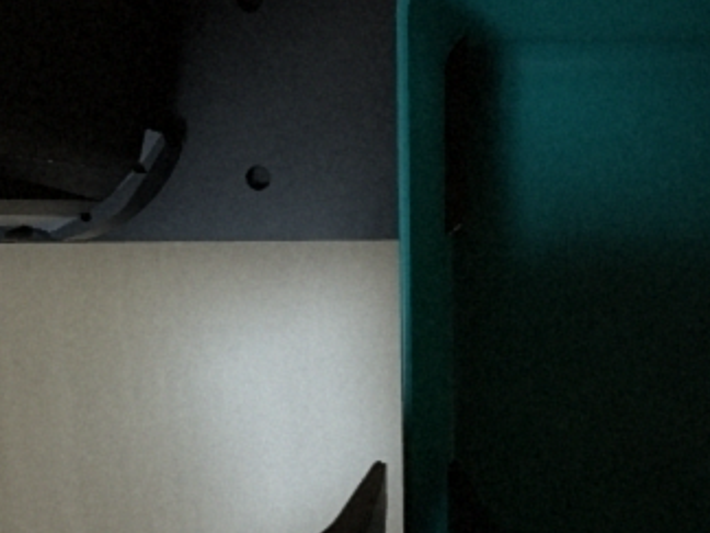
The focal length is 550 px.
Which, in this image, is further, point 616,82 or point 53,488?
point 53,488

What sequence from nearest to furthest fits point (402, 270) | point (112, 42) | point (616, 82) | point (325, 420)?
point (402, 270)
point (112, 42)
point (616, 82)
point (325, 420)

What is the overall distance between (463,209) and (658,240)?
0.192ft

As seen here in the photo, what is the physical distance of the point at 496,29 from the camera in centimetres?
12.7

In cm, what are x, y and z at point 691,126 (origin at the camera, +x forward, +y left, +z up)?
(13.8, -9.0, 3.8)

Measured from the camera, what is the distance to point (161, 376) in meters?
0.168

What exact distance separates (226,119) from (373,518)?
95 millimetres

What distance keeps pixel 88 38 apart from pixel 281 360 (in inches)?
3.57

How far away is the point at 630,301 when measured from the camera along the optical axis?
0.143 metres

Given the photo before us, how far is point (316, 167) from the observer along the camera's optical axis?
5.27 inches

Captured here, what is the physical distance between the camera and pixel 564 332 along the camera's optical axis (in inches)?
5.77

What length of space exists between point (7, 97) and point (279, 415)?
10.4 centimetres

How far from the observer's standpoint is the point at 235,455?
166 mm

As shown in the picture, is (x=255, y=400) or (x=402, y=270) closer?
(x=402, y=270)

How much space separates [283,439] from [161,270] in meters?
0.060

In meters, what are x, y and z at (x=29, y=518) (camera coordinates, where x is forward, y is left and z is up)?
(0.177, 0.097, -0.077)

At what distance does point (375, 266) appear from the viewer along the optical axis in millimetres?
156

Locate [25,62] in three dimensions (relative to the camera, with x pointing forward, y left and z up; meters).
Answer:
(0.094, 0.050, 0.031)

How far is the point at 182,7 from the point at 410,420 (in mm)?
107

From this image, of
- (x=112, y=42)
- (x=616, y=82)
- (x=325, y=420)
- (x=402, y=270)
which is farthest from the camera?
(x=325, y=420)

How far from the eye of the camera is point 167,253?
0.539 ft

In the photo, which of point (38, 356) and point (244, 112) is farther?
point (38, 356)

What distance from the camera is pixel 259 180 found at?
0.460ft
